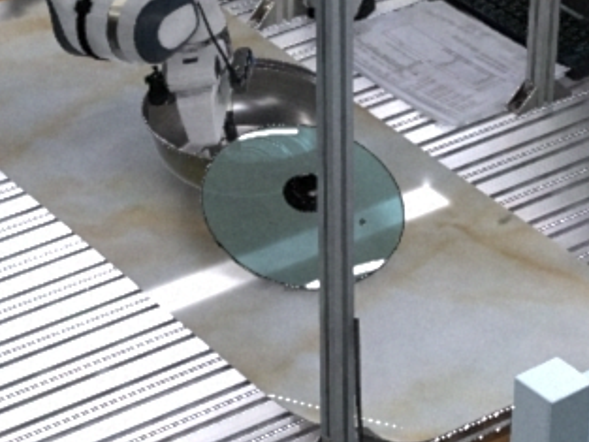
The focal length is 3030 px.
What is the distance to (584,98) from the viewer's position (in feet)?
13.950

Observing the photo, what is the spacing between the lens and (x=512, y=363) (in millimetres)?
3705

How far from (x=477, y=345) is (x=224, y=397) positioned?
32.9 cm

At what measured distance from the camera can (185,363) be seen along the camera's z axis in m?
3.713

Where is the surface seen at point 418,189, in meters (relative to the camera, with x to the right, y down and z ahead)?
(0.165, -0.043, 4.042)

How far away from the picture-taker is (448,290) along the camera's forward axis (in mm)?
3839

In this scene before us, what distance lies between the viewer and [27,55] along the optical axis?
432.8 centimetres

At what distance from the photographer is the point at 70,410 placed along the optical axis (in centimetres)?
361.4

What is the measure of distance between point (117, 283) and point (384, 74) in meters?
0.631

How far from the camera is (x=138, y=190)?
4028 mm

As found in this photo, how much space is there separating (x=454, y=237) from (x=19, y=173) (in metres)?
0.591

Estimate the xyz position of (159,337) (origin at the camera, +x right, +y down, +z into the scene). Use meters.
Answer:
(-0.167, 0.144, 3.747)

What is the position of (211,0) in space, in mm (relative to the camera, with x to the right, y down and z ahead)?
(-106, -281, 3898)

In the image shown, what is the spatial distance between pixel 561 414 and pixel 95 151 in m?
1.670

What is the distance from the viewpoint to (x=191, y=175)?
398.6cm

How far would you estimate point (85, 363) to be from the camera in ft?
12.126
